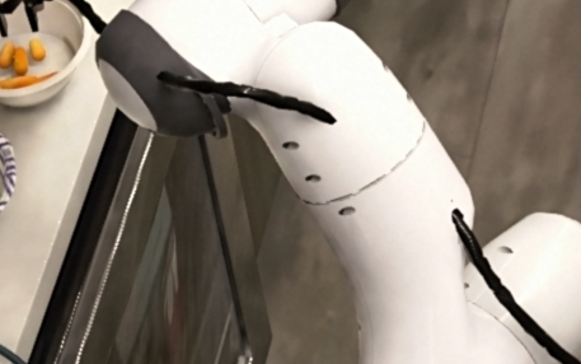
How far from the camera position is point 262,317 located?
113.46 inches

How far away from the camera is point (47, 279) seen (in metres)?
2.146

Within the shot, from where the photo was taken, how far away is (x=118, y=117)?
230.2 cm

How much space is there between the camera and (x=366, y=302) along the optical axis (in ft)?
5.403

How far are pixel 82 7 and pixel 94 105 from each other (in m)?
0.550

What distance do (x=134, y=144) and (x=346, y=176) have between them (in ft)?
2.390

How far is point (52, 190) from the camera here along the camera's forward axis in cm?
219.0

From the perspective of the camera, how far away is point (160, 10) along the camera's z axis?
1610 millimetres

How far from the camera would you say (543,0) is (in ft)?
11.158

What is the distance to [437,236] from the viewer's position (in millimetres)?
1613

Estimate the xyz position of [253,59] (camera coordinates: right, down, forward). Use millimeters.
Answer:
(-27, -89, 1601)

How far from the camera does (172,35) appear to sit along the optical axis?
1.601 m

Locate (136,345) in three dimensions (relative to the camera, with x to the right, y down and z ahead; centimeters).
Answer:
(-16.4, 17.4, 234.7)

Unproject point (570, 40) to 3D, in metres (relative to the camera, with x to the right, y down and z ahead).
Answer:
(0.423, -0.215, 3.347)
